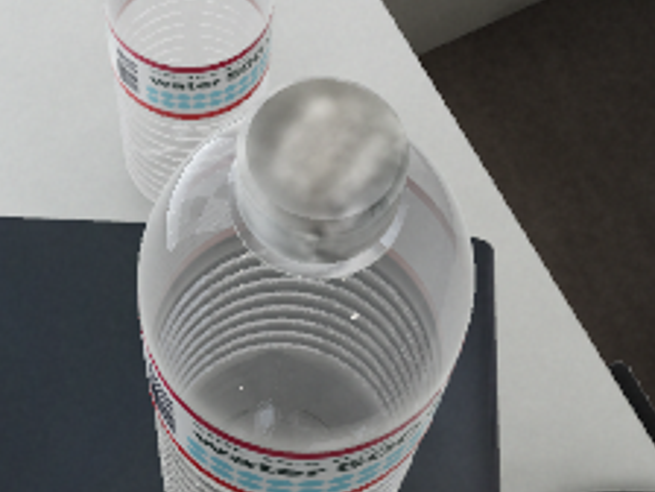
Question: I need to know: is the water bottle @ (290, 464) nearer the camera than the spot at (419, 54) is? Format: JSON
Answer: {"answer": true}

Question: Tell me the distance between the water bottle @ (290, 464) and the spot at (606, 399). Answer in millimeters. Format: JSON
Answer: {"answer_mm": 387}

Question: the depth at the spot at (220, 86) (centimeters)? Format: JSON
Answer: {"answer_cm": 55.6}

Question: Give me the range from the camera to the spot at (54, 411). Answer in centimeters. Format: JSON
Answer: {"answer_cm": 41.6}

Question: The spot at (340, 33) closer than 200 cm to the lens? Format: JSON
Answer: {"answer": true}

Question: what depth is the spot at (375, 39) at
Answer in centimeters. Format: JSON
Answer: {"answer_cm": 70.9}

